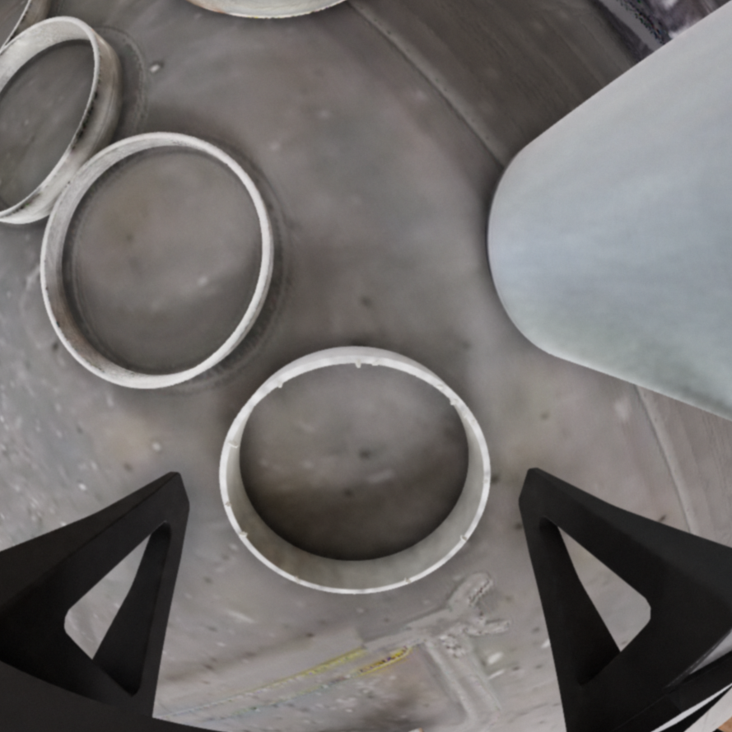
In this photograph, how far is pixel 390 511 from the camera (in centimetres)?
12.6

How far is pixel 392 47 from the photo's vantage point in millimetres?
100

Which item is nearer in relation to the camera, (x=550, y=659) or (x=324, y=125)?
(x=324, y=125)

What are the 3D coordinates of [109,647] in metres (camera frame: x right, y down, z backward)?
(-0.062, 0.071, -0.071)

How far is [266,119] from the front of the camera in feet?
0.336

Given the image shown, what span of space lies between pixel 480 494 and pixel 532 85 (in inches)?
5.04

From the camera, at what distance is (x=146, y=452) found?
0.119 metres

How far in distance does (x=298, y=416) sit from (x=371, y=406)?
0.022m

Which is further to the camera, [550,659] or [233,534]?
[550,659]

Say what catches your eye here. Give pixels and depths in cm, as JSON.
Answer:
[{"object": "white plastic pipe ring", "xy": [291, 564], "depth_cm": 11.6}]

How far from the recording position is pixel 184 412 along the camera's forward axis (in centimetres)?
11.7

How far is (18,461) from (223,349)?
0.107m

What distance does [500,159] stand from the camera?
108 millimetres

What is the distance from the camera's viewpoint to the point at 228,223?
0.354ft

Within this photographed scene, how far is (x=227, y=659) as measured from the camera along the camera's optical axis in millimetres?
138

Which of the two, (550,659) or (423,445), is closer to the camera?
(423,445)

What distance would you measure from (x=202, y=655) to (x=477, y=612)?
117 mm

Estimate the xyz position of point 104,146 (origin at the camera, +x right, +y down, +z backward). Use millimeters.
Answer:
(-82, -69, -98)
